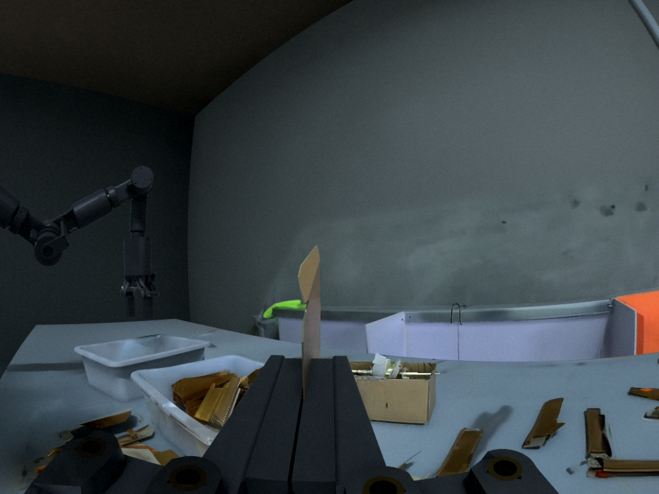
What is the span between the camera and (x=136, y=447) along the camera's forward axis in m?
0.319

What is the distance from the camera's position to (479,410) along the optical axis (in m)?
0.427

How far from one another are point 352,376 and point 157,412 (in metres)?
0.463

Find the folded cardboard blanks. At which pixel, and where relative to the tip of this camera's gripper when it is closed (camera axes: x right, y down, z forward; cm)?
(186, 390), offset (-23.3, 19.4, 34.6)

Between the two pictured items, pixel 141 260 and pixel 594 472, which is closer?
pixel 594 472

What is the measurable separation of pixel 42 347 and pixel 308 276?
1390 millimetres

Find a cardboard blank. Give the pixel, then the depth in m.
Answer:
[309, 283], 0.099 m

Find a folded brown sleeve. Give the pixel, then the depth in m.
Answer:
[603,463], 0.183 m

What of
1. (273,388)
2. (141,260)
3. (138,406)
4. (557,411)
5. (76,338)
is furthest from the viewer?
(76,338)

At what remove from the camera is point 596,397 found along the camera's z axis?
0.337 meters

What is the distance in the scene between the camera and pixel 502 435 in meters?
0.332

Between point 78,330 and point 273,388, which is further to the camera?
point 78,330

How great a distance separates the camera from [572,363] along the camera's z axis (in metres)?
0.522

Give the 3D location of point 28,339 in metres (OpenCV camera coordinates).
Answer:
(-1.367, 0.420, 0.880)

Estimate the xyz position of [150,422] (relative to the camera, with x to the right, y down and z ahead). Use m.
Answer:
(-0.315, 0.308, 0.417)

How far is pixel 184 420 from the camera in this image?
284 millimetres

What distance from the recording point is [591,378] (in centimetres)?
41.2

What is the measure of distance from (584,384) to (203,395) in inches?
27.28

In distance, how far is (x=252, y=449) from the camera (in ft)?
0.161

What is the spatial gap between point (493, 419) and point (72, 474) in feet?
1.709
